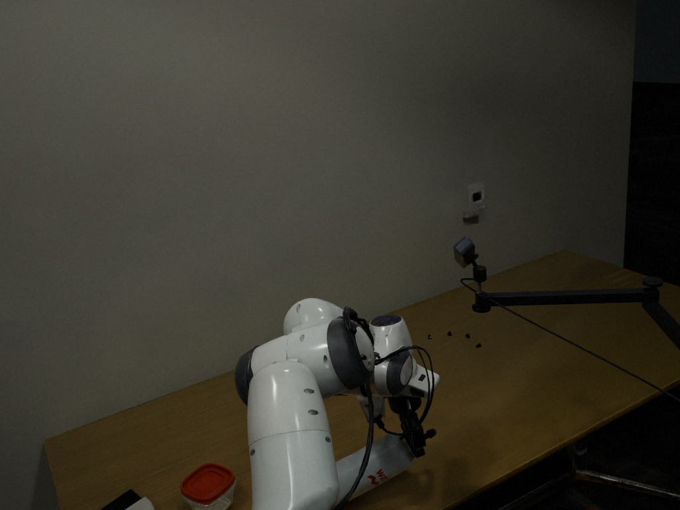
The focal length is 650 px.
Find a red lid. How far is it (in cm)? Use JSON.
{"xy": [197, 489], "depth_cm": 152.6}
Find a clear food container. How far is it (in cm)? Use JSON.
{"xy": [221, 503], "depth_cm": 151.9}
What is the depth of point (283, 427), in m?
0.822
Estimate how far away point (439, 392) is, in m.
1.924
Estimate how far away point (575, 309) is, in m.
2.313
